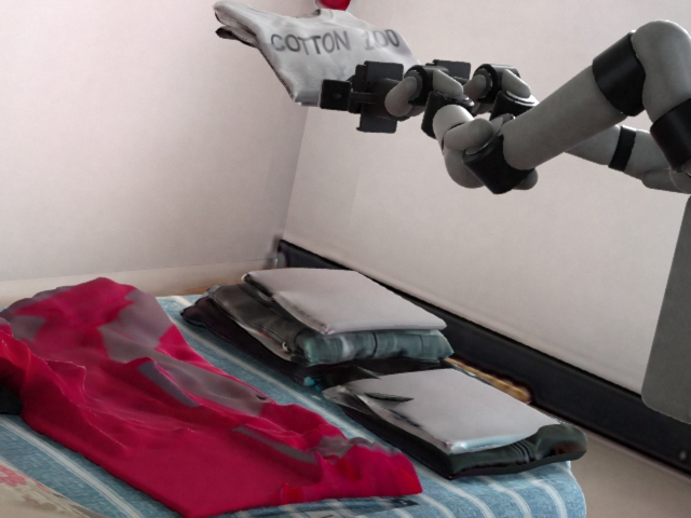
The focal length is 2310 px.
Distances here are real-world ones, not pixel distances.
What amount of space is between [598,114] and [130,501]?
737mm

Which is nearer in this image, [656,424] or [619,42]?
[619,42]

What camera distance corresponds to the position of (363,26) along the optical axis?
361.4cm

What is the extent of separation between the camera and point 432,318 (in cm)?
349.6

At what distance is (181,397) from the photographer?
3147 millimetres

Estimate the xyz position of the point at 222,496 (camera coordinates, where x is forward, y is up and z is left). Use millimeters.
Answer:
(2853, -295, 152)

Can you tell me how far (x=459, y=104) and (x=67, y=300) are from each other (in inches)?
25.77

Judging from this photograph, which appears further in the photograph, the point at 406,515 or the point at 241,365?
the point at 241,365

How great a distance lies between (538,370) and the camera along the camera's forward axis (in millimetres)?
5100

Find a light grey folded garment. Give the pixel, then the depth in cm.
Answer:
[446, 413], 326.5 cm

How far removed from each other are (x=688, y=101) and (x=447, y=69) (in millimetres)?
583

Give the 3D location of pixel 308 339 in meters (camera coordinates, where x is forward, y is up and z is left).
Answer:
(3.388, -0.118, 0.055)

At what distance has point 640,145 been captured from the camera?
10.657ft

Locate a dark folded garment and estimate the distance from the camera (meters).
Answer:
(299, 375), 3.387 meters

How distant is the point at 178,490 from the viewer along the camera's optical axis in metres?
2.845

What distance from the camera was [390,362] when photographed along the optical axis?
347.8 cm

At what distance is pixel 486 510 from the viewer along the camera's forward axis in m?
3.069

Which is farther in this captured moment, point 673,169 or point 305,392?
point 305,392

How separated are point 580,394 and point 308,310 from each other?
1713mm
